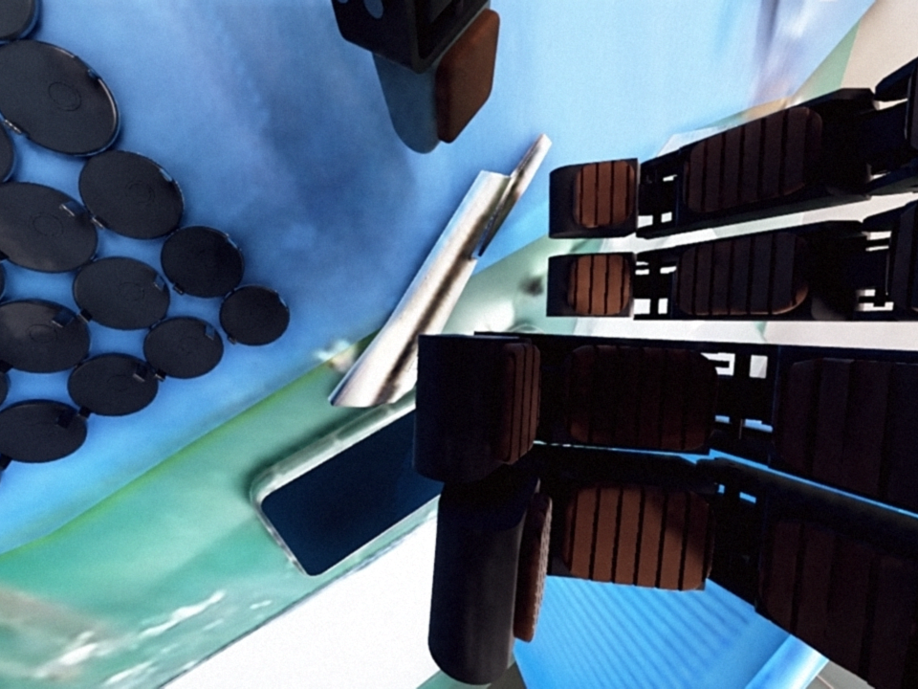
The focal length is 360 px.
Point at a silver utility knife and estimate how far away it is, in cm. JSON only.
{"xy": [445, 284], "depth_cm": 14.9}
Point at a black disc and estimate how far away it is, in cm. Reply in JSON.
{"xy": [31, 211], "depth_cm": 8.9}
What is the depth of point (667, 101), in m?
0.174
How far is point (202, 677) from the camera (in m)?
0.193
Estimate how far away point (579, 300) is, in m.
0.108
